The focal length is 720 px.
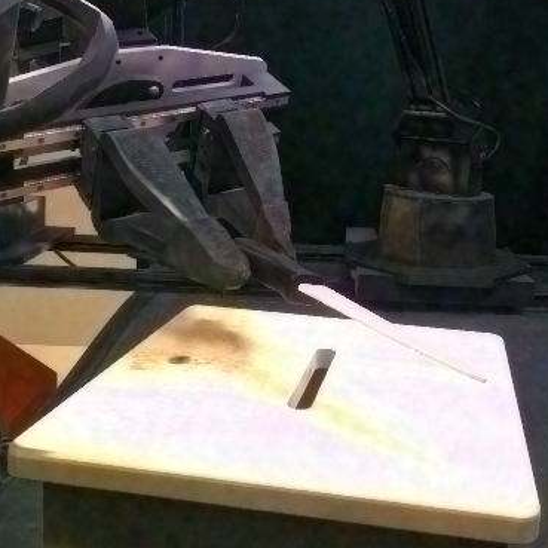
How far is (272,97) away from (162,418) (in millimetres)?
185

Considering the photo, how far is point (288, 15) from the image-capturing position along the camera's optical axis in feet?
2.926

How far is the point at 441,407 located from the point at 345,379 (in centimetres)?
3.9

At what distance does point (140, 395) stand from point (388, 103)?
77.6cm

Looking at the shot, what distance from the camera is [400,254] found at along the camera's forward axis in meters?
0.771

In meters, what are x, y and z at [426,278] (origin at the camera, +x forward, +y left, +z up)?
(0.716, -0.154, -0.004)

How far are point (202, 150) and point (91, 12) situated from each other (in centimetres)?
18.6

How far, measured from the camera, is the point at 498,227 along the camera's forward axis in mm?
963

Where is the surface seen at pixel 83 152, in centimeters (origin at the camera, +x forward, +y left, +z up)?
(31.4, 8.0, 5.3)

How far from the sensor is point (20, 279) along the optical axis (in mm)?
795

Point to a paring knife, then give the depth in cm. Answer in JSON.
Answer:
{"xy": [299, 285], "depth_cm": 26.6}

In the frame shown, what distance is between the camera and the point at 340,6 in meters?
0.922

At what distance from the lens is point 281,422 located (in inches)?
9.33

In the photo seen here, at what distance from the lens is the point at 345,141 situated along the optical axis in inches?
37.28

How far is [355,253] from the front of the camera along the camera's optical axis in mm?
813
